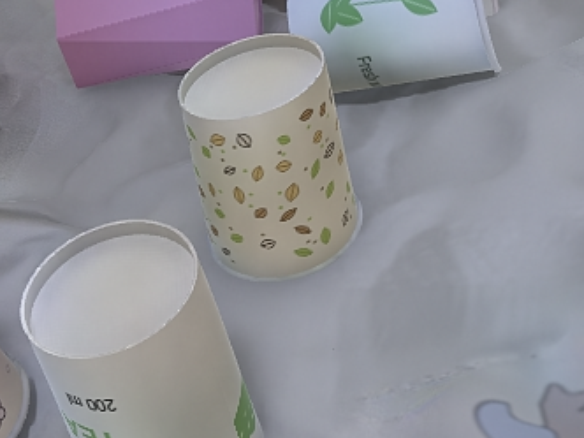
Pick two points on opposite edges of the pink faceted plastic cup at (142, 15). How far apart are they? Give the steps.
Real span: about 10.5 cm
Endpoints: (56, 21), (261, 9)
Span in the image = sqrt((261 - 56)^2 + (21 - 9)^2) = 205 px
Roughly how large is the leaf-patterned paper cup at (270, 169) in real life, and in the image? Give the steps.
Real span: about 9.2 cm
Endpoints: (238, 40), (297, 277)
Span in the image = sqrt((297 - 238)^2 + (277 - 40)^2) = 244 px
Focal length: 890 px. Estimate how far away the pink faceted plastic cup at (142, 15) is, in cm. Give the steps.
Distance from the camera = focal length * real span / span in the image = 890 * 10.5 / 205 = 45.6 cm
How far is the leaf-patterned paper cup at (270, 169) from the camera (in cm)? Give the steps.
Distance from the camera = focal length * real span / span in the image = 890 * 9.2 / 244 = 33.6 cm
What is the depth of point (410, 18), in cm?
36.3
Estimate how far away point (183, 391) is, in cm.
23.2
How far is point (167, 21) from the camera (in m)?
0.433
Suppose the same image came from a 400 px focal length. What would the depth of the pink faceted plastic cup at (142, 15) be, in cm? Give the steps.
Distance from the camera = focal length * real span / span in the image = 400 * 10.5 / 205 = 20.5 cm
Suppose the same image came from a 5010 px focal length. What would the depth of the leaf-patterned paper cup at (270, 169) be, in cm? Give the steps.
Distance from the camera = focal length * real span / span in the image = 5010 * 9.2 / 244 = 188.9 cm
